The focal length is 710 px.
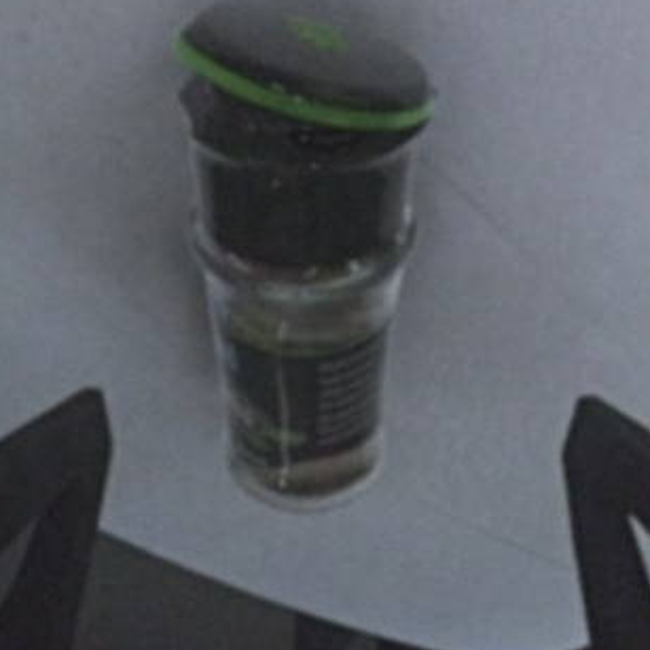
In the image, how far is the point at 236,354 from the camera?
132mm

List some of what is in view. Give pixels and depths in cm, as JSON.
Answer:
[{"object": "spice jar", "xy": [276, 113], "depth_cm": 9.7}]

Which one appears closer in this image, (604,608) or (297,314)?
(604,608)

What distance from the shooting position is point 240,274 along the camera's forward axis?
113 millimetres

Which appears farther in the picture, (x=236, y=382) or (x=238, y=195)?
(x=236, y=382)

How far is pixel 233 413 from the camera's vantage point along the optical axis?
0.493 ft

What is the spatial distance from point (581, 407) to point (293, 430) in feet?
0.192

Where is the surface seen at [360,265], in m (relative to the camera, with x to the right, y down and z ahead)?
(0.006, -0.010, 0.113)

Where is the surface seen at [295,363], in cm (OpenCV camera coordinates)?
(-0.5, 0.7, 12.7)

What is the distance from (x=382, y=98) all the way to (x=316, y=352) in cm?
5.0

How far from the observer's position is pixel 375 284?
0.115 m

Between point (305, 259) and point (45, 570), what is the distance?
0.063 metres

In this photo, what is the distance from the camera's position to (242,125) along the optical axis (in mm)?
98

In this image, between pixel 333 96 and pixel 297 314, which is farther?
pixel 297 314

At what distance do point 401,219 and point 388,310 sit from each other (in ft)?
0.066

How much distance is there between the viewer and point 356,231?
10.8 cm

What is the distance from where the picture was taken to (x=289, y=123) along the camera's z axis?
96 millimetres

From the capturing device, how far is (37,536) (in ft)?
0.329
